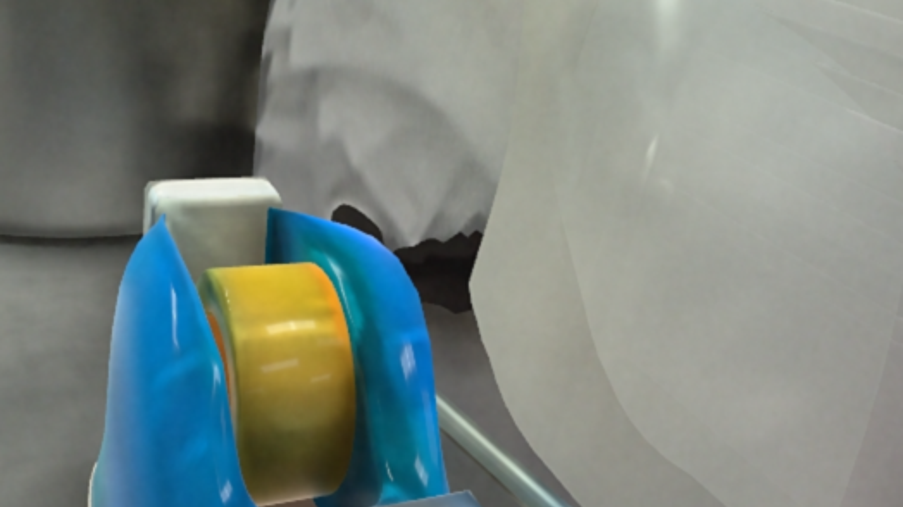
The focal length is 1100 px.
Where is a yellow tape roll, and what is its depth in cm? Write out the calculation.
Location: (264, 349)
Opposite edges: (261, 265), (317, 496)
Size in the image = √((317 − 261)² + (496 − 265)²) = 238 px
Actual size ≈ 3.7 cm
Depth = focal length × actual size ÷ size in the image = 1100 × 3.7 ÷ 238 = 17.1 cm
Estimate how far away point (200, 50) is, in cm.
31.8
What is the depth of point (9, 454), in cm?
22.6
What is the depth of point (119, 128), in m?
0.313
